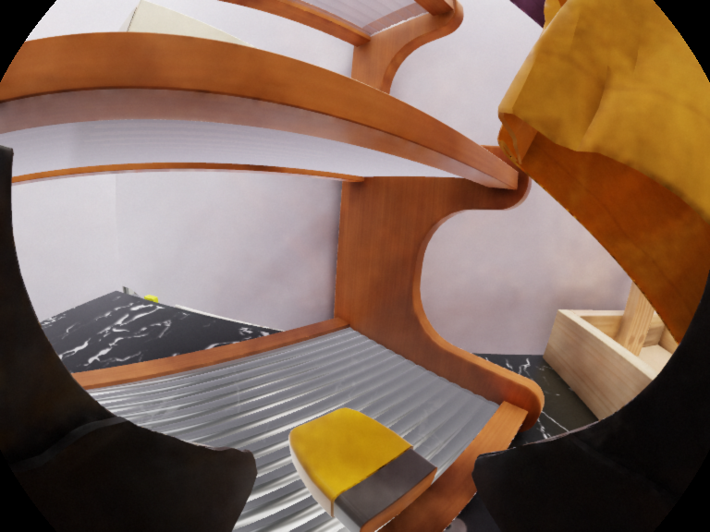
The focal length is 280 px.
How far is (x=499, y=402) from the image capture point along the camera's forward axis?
142 mm

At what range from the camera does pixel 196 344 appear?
0.215m

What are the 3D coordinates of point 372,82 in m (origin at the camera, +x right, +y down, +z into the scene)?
(0.014, -0.152, 0.194)

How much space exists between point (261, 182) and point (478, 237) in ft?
0.716

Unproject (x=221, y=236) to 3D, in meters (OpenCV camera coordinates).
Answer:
(-0.149, -0.032, 0.281)

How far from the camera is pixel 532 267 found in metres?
0.232

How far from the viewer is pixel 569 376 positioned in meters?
0.176

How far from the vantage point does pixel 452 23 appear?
0.132m

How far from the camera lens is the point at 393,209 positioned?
19.5cm

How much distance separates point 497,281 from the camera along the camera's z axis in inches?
9.47

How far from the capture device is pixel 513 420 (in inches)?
4.77

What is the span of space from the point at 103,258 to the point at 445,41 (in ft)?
1.759

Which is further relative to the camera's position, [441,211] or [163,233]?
[163,233]

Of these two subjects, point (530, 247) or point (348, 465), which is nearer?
point (348, 465)

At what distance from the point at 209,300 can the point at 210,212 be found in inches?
4.19

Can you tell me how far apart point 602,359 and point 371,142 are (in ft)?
0.729

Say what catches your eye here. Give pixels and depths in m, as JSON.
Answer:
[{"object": "yellow small block", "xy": [356, 459], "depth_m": 0.087}]

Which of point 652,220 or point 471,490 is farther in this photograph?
point 471,490
